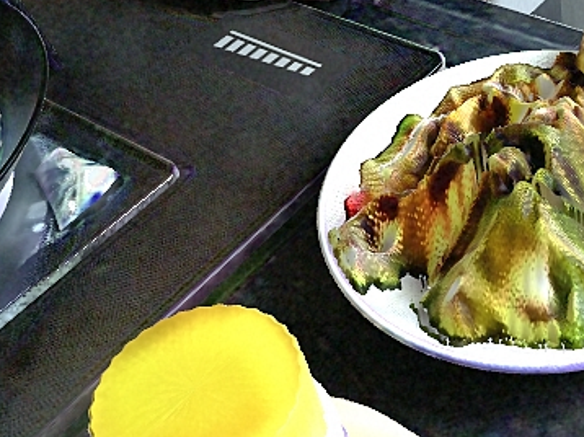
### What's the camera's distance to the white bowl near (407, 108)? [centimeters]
46.0 centimetres

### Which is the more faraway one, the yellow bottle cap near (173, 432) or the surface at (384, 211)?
the surface at (384, 211)

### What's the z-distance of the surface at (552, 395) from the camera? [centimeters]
37.2 centimetres

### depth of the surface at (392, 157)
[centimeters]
44.8 centimetres

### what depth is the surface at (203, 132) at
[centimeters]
50.1 centimetres

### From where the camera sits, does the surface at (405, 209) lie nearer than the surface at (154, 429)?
no

